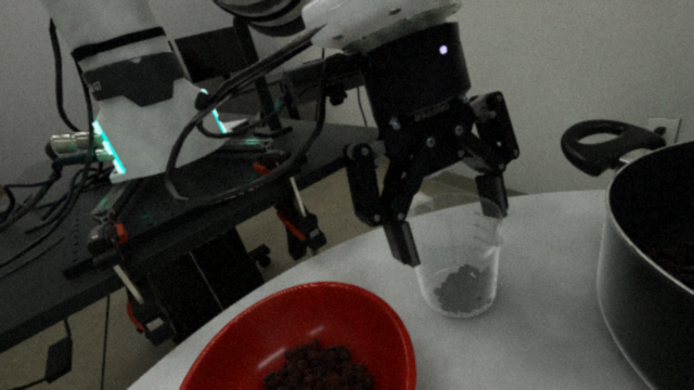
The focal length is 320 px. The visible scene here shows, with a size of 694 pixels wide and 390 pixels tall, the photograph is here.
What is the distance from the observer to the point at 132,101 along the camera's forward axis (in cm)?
40.5

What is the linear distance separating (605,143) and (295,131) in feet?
1.666

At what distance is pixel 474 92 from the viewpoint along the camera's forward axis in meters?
1.485

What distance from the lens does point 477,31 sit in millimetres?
1345

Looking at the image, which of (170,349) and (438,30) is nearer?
(438,30)

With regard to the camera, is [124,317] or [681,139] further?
[124,317]

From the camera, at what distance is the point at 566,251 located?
321 millimetres

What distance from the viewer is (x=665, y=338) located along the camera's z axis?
0.166m

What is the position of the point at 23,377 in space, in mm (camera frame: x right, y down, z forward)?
(-1357, 766, 1344)

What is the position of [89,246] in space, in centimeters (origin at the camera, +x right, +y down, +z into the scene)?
(-22.4, 4.5, 27.9)

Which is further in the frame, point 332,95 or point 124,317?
point 124,317

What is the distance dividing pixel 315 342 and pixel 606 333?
0.227 metres

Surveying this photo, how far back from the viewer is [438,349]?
0.861 ft

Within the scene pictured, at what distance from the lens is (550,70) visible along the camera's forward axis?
3.858 feet

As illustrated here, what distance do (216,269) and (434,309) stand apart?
333 mm

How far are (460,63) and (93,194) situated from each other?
24.23 inches

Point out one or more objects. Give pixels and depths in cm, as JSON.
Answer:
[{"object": "pot", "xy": [663, 204], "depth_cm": 27.5}, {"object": "red bowl", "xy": [301, 312], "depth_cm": 28.4}]

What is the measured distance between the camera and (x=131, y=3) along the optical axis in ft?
1.265
